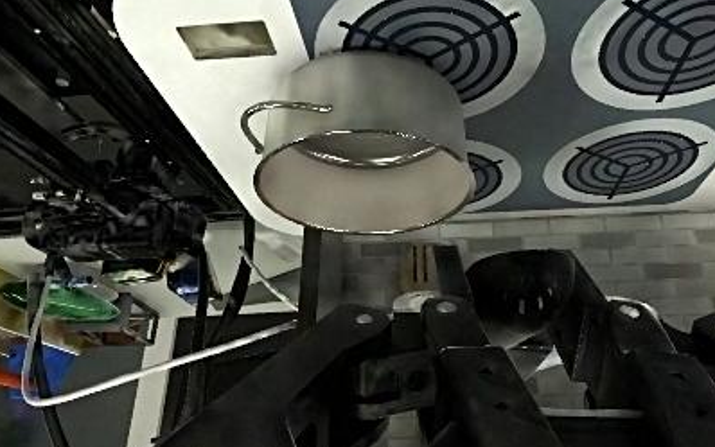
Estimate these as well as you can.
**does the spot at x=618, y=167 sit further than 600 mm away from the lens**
no

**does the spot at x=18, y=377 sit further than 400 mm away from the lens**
yes

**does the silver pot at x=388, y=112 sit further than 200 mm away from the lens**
yes

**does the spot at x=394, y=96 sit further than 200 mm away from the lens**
yes

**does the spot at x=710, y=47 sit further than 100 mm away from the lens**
yes

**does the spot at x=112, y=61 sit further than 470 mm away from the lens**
no

